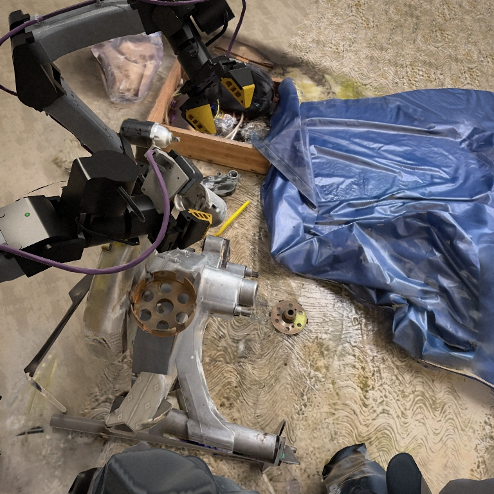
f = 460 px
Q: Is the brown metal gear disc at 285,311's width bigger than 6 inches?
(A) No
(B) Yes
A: (A)
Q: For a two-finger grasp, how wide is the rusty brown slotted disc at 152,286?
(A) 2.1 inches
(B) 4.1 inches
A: (B)
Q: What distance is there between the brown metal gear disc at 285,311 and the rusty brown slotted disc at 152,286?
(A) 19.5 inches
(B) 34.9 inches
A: (A)
